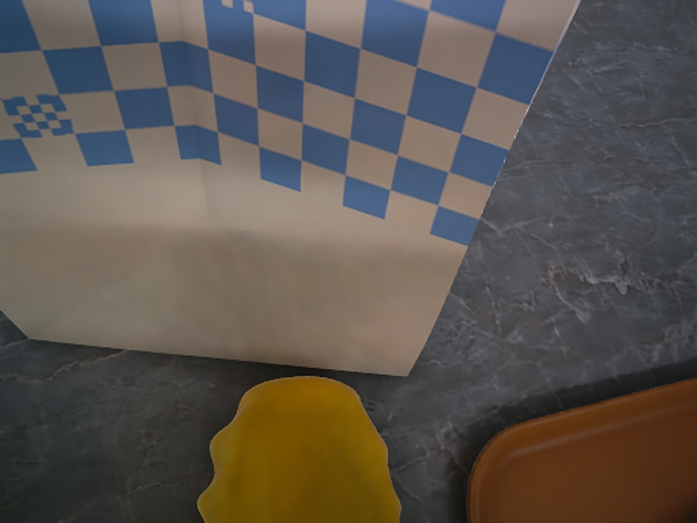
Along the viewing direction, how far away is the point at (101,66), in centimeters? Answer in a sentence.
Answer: The point at (101,66) has a depth from the camera of 12.2cm.
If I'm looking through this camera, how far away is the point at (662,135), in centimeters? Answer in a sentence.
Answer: In camera coordinates, the point at (662,135) has a depth of 29.5cm.
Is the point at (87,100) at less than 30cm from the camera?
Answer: Yes
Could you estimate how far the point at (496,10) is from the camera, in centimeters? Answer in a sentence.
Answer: The image puts the point at (496,10) at a depth of 8.9cm.
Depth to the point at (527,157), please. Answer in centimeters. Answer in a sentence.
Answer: The distance between the camera and the point at (527,157) comes out to 28.2cm.
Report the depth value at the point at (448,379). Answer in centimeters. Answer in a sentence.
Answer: The point at (448,379) has a depth from the camera of 22.5cm.
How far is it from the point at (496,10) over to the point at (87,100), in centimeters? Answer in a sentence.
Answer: As the crow flies, the point at (496,10) to the point at (87,100) is 9.1cm.
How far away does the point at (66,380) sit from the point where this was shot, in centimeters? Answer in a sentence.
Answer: The camera sees the point at (66,380) at a depth of 21.4cm.
